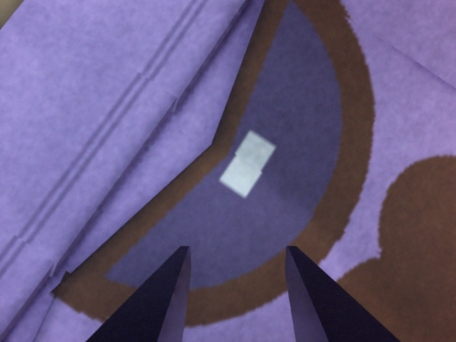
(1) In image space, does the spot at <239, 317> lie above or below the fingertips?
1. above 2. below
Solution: 2
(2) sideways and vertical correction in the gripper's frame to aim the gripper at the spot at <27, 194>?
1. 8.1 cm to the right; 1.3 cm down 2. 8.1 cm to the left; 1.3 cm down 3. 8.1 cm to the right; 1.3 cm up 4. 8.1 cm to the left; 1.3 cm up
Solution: 2
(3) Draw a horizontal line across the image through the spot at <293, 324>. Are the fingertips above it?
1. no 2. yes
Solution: 2
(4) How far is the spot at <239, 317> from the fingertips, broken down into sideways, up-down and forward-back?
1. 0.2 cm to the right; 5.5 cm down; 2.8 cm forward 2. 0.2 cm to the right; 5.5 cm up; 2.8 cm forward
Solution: 1
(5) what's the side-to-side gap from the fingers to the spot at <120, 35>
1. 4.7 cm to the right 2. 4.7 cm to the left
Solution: 2
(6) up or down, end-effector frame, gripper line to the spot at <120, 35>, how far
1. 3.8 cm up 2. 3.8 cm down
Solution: 1
